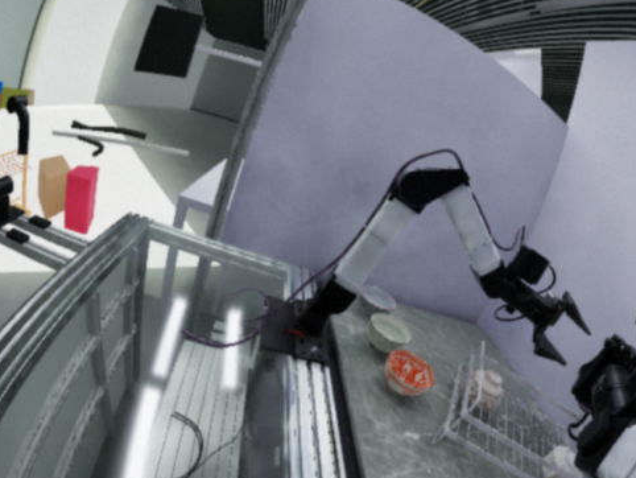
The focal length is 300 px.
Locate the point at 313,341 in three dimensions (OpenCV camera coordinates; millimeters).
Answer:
(-9, 214, 609)

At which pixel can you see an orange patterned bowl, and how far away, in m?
[397, 373], 0.607 m

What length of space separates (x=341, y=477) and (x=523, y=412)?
636 mm

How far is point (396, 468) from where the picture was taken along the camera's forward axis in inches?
15.37

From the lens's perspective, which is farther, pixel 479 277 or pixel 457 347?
pixel 457 347

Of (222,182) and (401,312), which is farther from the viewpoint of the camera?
(401,312)

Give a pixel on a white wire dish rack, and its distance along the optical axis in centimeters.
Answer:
[487, 359], 62.2 centimeters

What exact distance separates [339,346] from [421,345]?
0.283 metres

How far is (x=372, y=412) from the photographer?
19.62 inches

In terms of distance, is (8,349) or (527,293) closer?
(8,349)

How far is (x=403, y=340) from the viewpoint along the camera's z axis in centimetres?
70.3

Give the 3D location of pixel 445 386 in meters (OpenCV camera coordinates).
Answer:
(0.319, 0.360, 0.644)

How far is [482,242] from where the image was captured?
19.98 inches

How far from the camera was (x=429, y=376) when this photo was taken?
571 mm

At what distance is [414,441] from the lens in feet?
1.496

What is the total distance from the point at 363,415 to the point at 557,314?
16.59 inches

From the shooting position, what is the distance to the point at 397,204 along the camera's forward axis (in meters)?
0.514

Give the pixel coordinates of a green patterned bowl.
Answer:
[392, 333]

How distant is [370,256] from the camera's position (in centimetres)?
55.6

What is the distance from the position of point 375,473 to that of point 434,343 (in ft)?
1.696
